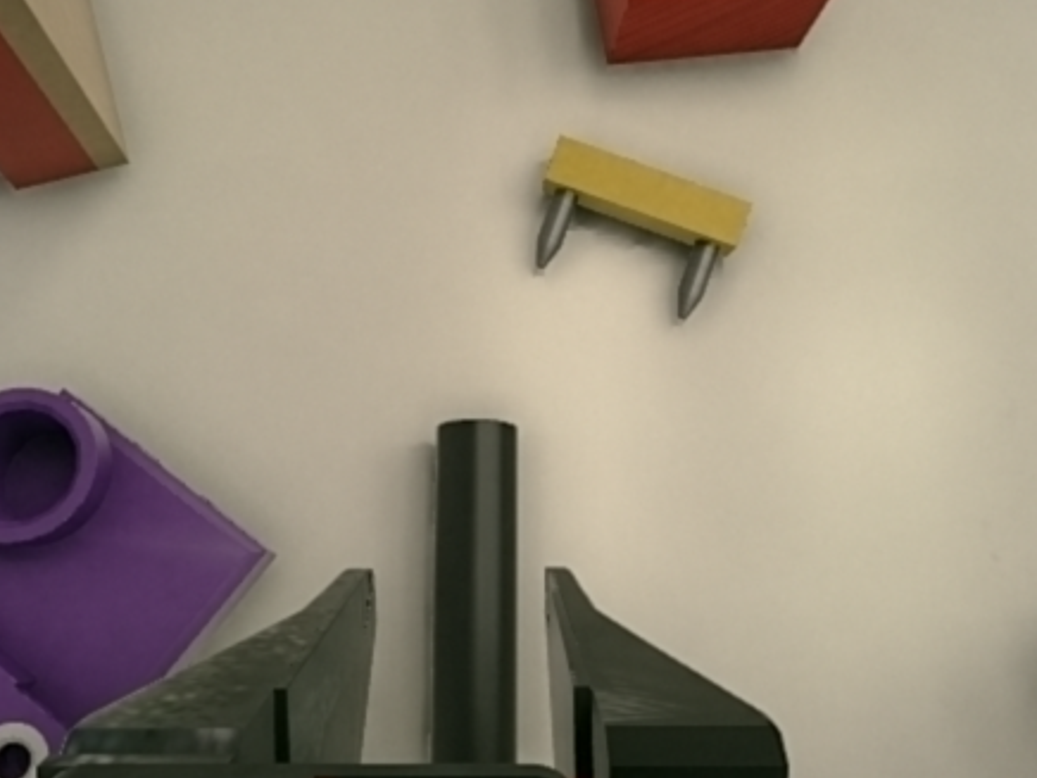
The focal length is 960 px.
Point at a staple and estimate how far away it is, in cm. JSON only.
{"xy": [591, 167], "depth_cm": 25.2}
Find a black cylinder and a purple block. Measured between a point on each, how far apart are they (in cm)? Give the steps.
Black cylinder: at (467, 565), depth: about 21.6 cm
Purple block: at (53, 576), depth: about 21.1 cm
Gap in the image plane: about 9.1 cm
Depth gap = 21.6 - 21.1 = 0.5 cm
Total distance = sqrt(gap in the image plane^2 + depth gap^2) = sqrt(9.1^2 + 0.5^2) = 9.1 cm
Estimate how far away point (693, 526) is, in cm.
24.2
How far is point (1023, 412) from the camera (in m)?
0.257
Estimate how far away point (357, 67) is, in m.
0.270
